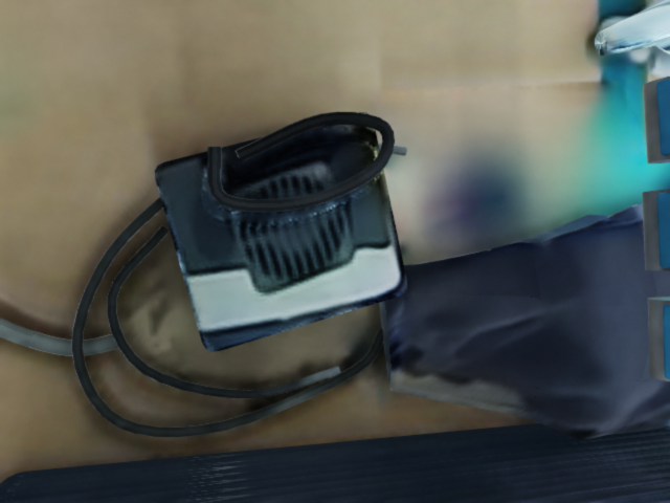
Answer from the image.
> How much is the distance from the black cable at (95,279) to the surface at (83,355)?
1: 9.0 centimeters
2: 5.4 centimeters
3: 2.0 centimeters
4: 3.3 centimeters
4: 3.3 centimeters
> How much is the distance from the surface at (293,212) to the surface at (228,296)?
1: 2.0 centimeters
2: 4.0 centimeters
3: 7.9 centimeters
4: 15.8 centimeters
2: 4.0 centimeters
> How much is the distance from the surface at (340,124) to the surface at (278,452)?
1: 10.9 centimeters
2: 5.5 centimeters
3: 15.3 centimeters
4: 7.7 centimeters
3: 15.3 centimeters
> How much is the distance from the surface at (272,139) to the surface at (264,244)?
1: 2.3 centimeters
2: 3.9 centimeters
2: 3.9 centimeters
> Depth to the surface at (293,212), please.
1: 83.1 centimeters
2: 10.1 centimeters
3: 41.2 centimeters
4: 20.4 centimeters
4: 20.4 centimeters
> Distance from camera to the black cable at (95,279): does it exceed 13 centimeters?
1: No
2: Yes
2: Yes
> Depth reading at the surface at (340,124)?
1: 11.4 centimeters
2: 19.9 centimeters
2: 19.9 centimeters
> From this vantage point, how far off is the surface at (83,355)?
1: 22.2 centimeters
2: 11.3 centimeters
1: 22.2 centimeters
